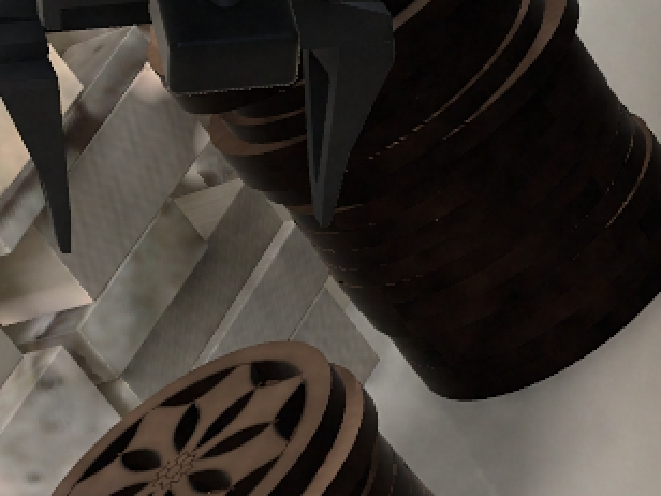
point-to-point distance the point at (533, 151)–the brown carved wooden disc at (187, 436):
0.6 ft
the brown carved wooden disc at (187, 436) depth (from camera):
4.1 ft
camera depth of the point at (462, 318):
4.3 ft
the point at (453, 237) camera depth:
4.3 ft
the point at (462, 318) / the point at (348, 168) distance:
0.3 ft
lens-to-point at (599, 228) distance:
4.3 ft
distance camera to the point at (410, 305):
4.3 ft
